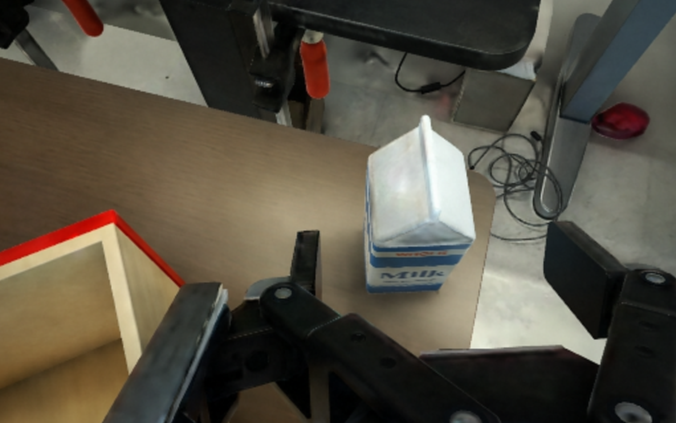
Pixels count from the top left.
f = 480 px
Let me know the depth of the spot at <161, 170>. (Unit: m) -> Approximately 0.283 m.
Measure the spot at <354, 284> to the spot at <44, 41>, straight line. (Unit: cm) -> Approximately 135.7 cm.
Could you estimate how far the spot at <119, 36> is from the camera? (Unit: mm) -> Approximately 1259 mm.
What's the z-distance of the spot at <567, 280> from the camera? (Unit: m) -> Approximately 0.147 m.
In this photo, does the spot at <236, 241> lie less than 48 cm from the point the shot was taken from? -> Yep.
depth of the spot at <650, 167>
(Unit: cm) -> Approximately 107.1 cm.
